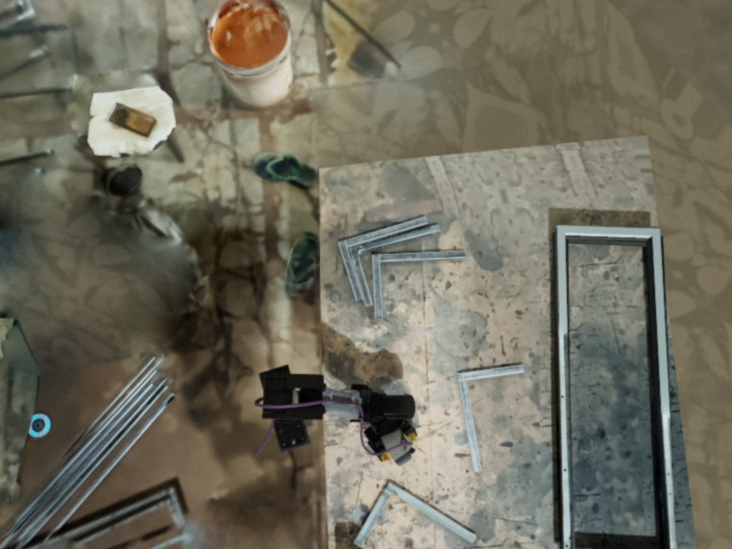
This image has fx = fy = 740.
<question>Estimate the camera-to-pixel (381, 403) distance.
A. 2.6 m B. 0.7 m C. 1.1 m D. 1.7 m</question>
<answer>D. 1.7 m</answer>
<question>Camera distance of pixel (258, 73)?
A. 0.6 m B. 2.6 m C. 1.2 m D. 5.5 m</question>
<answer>B. 2.6 m</answer>
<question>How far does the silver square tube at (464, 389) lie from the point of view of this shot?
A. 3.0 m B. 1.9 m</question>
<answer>B. 1.9 m</answer>
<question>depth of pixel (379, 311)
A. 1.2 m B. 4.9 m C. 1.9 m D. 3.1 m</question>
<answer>C. 1.9 m</answer>
